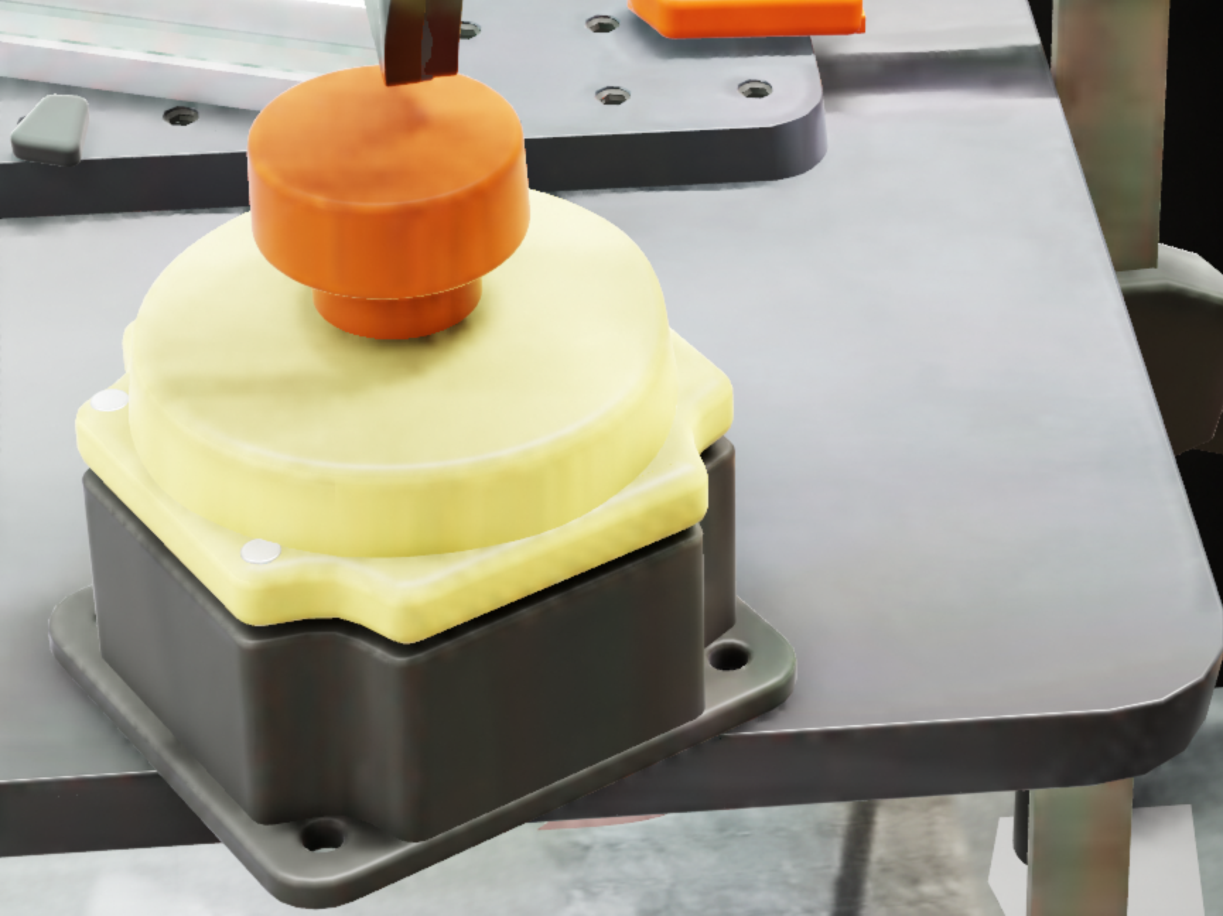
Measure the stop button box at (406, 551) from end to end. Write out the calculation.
Physical size ~ 9.6 cm
Edge pixels: (250, 207), (529, 821)
Size in the image = sqrt((529 - 250)**2 + (821 - 207)**2) = 674 px
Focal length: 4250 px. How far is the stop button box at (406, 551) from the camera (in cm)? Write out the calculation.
Distance = focal length * physical size / size in the image = 4250 * 9.6 / 674 = 60.5 cm
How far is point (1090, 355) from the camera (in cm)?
70.8
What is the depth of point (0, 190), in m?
0.739
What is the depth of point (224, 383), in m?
0.591
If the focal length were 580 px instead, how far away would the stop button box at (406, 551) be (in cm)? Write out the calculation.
Distance = focal length * physical size / size in the image = 580 * 9.6 / 674 = 8.3 cm
